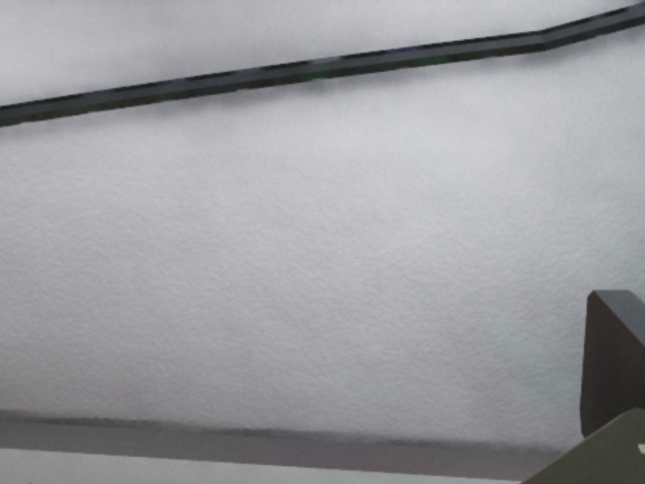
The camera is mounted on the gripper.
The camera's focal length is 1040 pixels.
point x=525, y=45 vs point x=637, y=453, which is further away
point x=525, y=45
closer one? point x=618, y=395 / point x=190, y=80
point x=618, y=395
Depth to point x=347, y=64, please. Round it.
8 inches
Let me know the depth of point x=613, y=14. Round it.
8 inches
